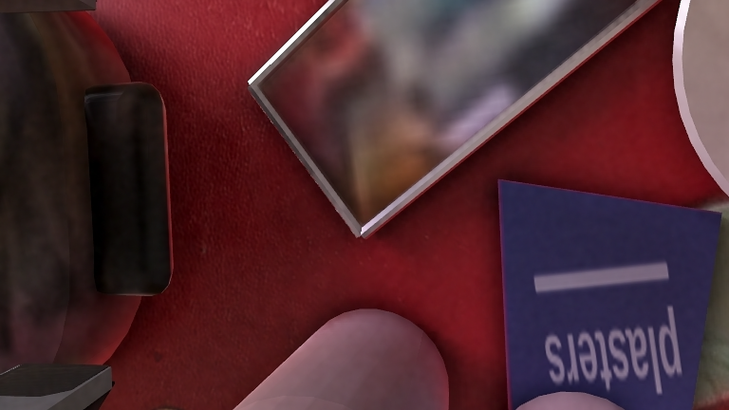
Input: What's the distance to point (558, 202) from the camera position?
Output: The camera is 18.7 centimeters from point (558, 202).
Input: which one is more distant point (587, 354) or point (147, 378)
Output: Point (147, 378) is further.
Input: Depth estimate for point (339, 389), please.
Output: Approximately 13.0 centimeters.
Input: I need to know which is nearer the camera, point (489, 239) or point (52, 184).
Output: Point (52, 184) is closer to the camera.
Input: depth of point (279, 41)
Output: Roughly 21.7 centimeters.
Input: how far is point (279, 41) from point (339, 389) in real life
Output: Around 15.1 centimeters, point to point.
